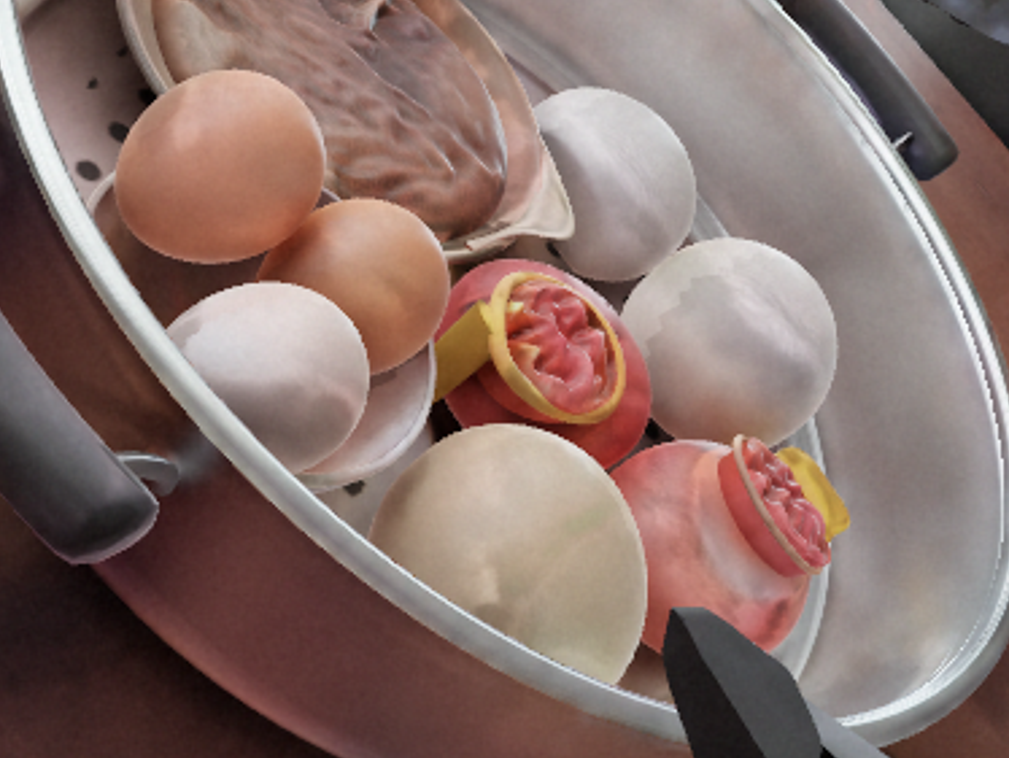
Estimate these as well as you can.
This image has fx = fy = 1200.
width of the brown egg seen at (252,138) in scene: 2.1 in
